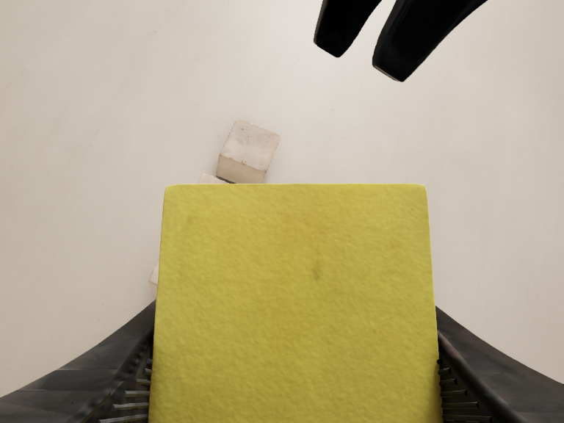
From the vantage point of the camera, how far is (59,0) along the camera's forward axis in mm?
391

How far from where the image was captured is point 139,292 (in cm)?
31.4

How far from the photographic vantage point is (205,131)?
37.6 centimetres

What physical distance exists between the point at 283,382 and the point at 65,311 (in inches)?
10.50

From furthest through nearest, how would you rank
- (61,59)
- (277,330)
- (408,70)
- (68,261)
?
1. (61,59)
2. (68,261)
3. (408,70)
4. (277,330)

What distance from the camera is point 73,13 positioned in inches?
15.34

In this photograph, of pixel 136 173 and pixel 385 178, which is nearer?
pixel 136 173

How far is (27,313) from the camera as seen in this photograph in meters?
0.292

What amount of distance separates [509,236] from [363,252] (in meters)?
0.381

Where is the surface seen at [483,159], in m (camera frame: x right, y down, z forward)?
(0.214, -0.055, 0.438)

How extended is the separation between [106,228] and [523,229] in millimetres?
392

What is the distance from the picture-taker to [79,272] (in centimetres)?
31.0

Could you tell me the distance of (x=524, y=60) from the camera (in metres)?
0.511

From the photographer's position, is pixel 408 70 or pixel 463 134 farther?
pixel 463 134

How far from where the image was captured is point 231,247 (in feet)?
0.300

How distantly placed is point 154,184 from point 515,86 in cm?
42.8

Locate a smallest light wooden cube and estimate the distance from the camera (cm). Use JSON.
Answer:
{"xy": [239, 157], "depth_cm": 33.0}

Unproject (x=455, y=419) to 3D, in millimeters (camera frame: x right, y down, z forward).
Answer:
(32, 39, 77)
